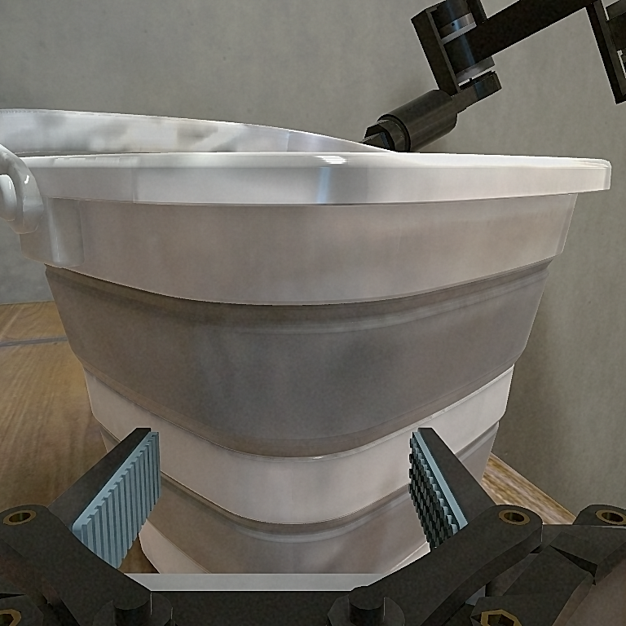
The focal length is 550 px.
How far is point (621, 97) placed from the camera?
0.72 meters

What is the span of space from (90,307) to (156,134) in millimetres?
166

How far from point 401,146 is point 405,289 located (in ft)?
2.09

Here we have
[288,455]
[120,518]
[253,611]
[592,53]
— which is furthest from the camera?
[592,53]

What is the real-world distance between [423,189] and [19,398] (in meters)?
0.47

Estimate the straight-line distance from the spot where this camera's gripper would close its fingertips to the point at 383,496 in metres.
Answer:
0.04

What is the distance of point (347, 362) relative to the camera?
16.2cm

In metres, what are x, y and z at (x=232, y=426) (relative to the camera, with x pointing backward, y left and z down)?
(-0.173, 0.025, 0.035)

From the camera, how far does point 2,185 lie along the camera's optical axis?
16.8 centimetres

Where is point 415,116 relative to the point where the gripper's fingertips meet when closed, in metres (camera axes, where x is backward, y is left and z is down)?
(-0.558, -0.149, -0.316)

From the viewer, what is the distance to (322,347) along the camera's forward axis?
0.518 ft

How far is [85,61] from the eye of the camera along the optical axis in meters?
0.81

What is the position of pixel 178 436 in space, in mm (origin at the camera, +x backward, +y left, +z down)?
(-200, 49, 45)

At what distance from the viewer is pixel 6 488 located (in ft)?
1.16

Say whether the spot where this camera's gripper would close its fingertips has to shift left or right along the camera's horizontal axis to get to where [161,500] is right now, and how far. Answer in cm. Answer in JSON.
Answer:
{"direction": "left", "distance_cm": 5.4}

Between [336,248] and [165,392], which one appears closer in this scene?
[336,248]

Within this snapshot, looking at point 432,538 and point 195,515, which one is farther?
point 195,515

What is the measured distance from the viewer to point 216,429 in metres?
0.18

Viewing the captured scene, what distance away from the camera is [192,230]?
14.6 cm

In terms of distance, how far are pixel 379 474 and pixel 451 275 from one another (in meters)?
0.07

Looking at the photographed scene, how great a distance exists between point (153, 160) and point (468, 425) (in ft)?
0.55

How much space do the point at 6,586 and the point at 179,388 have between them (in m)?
0.09

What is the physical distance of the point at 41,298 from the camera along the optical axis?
86.2cm

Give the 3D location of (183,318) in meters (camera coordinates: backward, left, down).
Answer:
(-0.165, 0.038, 0.002)

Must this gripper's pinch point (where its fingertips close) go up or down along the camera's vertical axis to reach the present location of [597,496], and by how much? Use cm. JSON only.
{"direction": "down", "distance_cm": 40.5}

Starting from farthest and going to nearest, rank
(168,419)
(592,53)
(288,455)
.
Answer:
(592,53) → (168,419) → (288,455)

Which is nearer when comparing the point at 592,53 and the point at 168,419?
the point at 168,419
